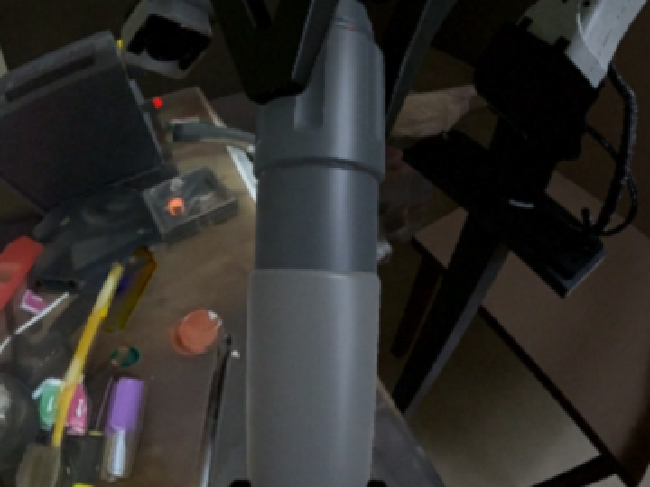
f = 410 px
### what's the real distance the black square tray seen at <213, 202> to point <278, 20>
291 millimeters

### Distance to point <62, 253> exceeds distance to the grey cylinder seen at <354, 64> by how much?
206 millimeters

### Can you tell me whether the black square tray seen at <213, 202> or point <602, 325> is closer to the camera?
The black square tray seen at <213, 202>

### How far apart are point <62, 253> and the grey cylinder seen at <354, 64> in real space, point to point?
306 millimeters

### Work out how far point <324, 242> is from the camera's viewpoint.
74 millimeters

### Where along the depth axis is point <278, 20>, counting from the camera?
73 millimeters

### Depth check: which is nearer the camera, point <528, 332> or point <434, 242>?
Point <528, 332>

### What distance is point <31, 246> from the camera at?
287 millimeters

